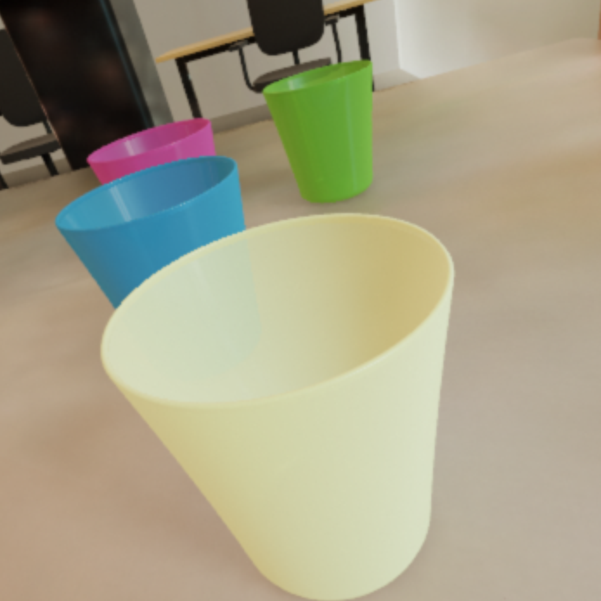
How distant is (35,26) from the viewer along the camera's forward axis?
2.294ft

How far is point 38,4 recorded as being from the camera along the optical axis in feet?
2.256

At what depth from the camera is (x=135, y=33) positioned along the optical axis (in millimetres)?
800

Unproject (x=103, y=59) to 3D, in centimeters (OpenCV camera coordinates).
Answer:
(-27.6, -34.6, 72.5)

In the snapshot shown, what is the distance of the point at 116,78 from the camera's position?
0.738 m

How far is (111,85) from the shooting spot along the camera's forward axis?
0.741 m

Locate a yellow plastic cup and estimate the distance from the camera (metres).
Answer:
(264,374), 0.166 metres

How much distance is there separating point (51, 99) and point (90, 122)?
0.059 meters

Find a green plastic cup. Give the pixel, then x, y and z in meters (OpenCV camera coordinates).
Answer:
[333,122], at (0.021, -0.127, 0.358)

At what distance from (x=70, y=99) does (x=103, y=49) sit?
0.086 metres

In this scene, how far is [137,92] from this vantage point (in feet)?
2.468

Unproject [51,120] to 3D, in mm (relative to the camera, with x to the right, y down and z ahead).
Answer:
(-368, -278, 759)

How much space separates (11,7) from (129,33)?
151 millimetres

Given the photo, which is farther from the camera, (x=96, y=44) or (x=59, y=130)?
(x=59, y=130)

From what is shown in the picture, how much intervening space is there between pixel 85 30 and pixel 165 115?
18.2 centimetres

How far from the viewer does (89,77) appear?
734 mm

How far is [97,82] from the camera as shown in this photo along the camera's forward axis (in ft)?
2.421

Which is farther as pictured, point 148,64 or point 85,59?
point 148,64
